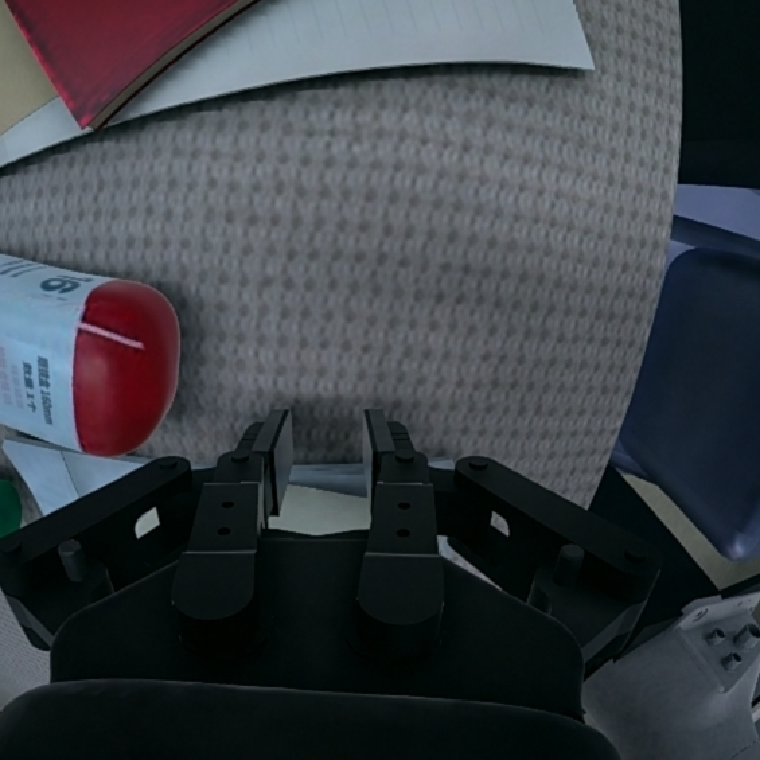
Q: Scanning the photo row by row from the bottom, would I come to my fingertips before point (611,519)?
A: No.
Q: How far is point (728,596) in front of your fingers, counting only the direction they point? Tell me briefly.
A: 3.8 cm ahead.
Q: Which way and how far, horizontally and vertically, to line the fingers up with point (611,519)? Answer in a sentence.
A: Slide 28.8 cm right and 19.9 cm down.
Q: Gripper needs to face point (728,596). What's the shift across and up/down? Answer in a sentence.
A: Jog 34.4 cm right and 20.9 cm down.
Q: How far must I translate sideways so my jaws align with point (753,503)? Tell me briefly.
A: About 26.8 cm right.
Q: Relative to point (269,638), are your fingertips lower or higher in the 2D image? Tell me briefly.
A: The fingertips are higher in the 2D image.
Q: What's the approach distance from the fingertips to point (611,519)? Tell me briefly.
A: Something like 18.7 cm.
